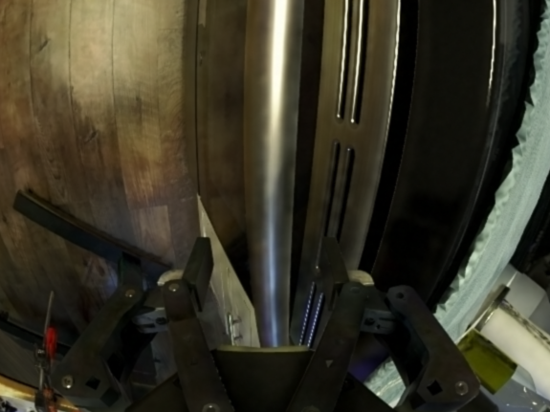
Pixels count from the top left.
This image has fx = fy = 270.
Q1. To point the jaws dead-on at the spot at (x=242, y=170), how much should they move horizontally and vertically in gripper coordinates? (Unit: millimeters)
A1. Left 37 mm and down 38 mm.

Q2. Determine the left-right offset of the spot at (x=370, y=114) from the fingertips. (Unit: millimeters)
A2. Right 57 mm.

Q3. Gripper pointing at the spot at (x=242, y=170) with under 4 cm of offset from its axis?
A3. No.

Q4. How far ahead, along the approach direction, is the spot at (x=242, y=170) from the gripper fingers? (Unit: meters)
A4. 0.220 m.

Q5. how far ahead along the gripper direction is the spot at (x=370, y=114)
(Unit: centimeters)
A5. 1.6 cm.

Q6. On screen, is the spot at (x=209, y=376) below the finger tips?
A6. Yes.

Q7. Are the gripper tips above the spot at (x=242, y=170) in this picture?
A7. No.

